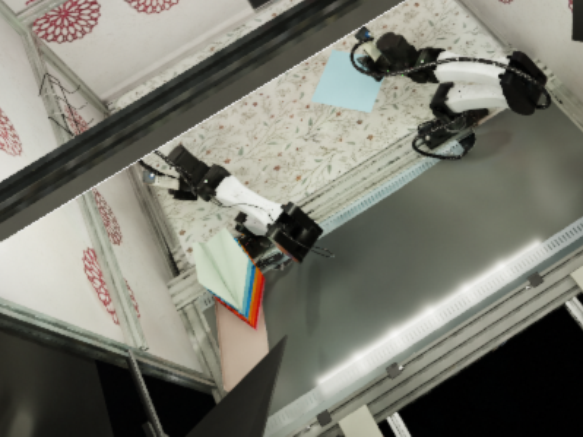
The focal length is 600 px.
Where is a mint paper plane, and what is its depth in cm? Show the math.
Position in the image: (209, 257)
Endpoints: (201, 284), (246, 264)
Apparent size = sqrt((246 - 201)^2 + (284 - 264)^2) = 49 px
True size ≈ 12.4 cm
Distance from the camera = focal length * true size / apparent size = 600 * 12.4 / 49 = 151.8 cm
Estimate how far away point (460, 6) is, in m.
1.927
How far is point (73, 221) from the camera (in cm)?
132.3
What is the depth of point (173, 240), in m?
1.770
